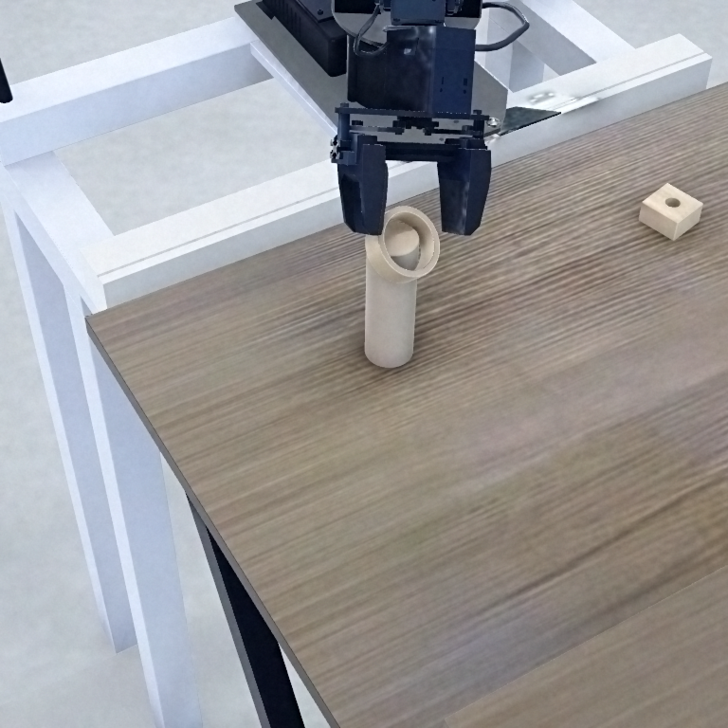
### Quick check: width of the small wooden block located at (679,208)?
A) 4 centimeters
B) 2 centimeters
A) 4 centimeters

